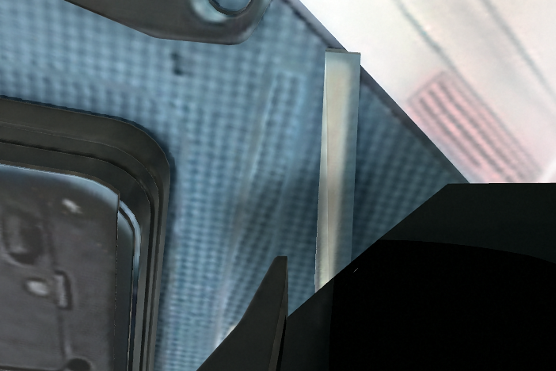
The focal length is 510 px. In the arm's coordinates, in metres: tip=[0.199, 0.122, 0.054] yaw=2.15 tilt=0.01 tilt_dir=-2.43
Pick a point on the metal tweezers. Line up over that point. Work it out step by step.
Metal tweezers: at (340, 64)
Going straight down, the gripper lands at: (330, 228)
Error right in the image ≈ 0.001 m
Error up in the image ≈ 0.051 m
Image right, in the arm's axes = (cos(yaw), sin(yaw)) = (cos(2.15), sin(2.15)) = (-0.547, 0.837)
Image up, in the arm's axes = (-sin(yaw), cos(yaw)) = (-0.837, -0.547)
Move = error right · image right + error up · image up = 0.001 · (-0.547, 0.837) + 0.051 · (-0.837, -0.547) = (-0.043, -0.027) m
Goal = tip + move = (0.199, 0.122) + (-0.043, -0.027) = (0.156, 0.095) m
Distance to move = √((-0.043)² + (-0.027)²) = 0.051 m
Lined up before the move (within 0.02 m)? 0.051 ≥ 0.02, so no
